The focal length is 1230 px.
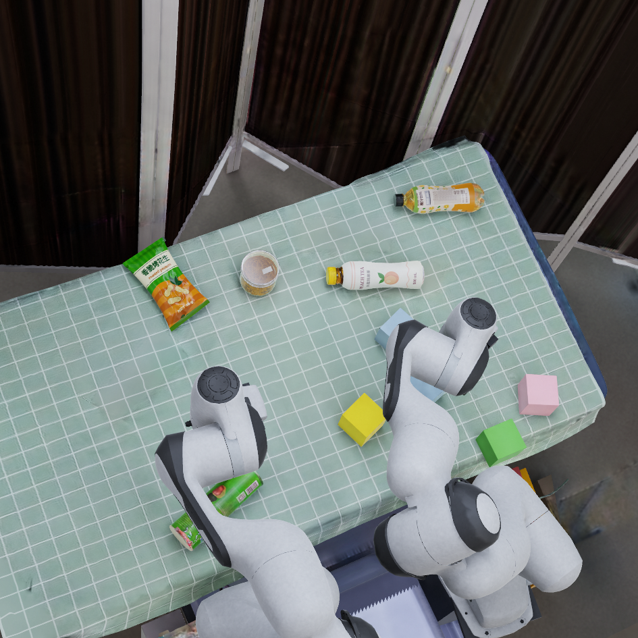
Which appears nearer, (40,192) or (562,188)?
(40,192)

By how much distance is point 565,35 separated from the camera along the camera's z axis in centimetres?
268.2

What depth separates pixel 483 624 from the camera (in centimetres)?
249.5

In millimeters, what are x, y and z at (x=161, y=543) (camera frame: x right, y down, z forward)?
(-322, 459, 2503)

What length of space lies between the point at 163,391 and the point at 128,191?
513mm

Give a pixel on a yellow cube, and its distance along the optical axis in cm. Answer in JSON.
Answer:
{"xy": [368, 413], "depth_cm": 259.6}

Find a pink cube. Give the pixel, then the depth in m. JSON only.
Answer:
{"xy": [538, 397], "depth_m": 2.663}

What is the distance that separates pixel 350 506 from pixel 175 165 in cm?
89.5

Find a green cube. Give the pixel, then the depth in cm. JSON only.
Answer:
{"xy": [493, 439], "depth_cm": 261.3}

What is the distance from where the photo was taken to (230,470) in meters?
1.99

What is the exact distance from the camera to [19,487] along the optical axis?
2509 mm

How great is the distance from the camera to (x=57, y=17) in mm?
2216

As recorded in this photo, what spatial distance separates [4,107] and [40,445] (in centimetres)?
69.6

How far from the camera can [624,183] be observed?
316.8 centimetres

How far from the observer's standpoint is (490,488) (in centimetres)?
223.5

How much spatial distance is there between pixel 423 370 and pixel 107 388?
0.74 meters

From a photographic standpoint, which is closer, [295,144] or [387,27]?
[387,27]

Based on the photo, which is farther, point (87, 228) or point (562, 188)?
point (562, 188)

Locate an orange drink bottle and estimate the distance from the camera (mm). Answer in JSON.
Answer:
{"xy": [418, 198], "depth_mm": 2824}

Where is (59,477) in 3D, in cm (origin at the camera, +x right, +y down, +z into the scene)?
(-53.4, 32.7, 252.7)

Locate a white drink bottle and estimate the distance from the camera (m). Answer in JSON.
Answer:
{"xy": [385, 275], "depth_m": 2.743}

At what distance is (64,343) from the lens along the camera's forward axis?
263.9cm
